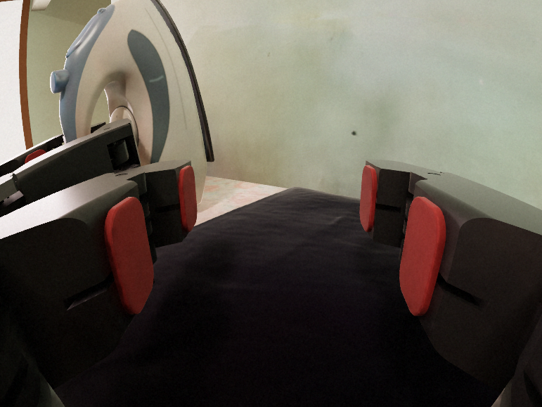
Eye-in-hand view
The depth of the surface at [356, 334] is 13.6 centimetres.
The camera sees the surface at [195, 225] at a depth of 28.0 centimetres.
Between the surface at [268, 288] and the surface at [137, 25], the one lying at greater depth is the surface at [137, 25].
